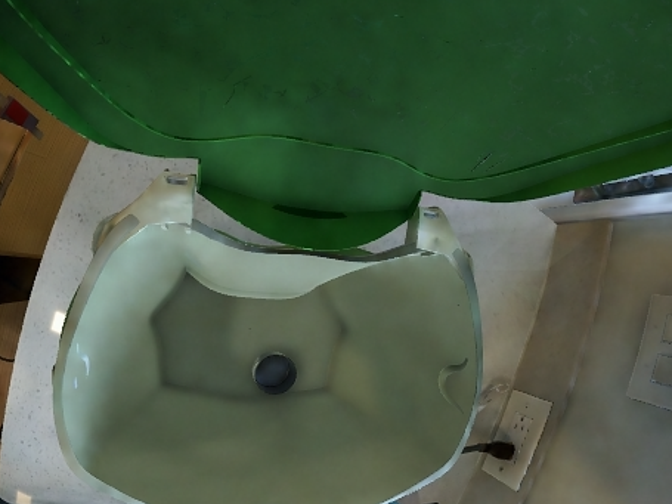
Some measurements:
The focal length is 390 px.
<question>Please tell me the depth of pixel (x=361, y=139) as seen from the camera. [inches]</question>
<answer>Around 6.5 in.</answer>
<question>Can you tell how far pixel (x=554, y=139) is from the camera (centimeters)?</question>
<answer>Around 15.9 cm.</answer>
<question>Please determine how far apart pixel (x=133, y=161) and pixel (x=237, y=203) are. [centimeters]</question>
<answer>Around 26.3 cm.</answer>
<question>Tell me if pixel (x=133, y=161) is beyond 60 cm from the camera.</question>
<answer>No.</answer>
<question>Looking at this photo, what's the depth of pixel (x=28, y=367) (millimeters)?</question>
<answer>Around 321 mm.</answer>
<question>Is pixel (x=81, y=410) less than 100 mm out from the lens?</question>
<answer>No.</answer>
